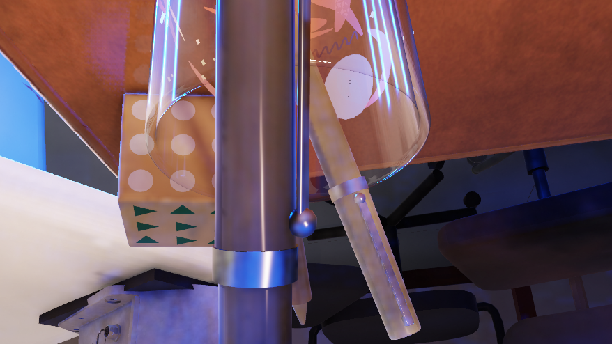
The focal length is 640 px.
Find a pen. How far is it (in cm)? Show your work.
Location: (245, 172)
Opposite edges: (214, 214), (315, 215)
Span in pixels = sqrt((315 - 214)^2 + (215 - 214)^2) = 101 px
Physical span ≈ 1.1 cm
Distance = focal length * physical span / span in pixels = 640 * 1.1 / 101 = 7.0 cm
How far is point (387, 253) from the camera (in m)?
0.195
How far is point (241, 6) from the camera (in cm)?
6.9
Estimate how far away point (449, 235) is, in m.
1.384
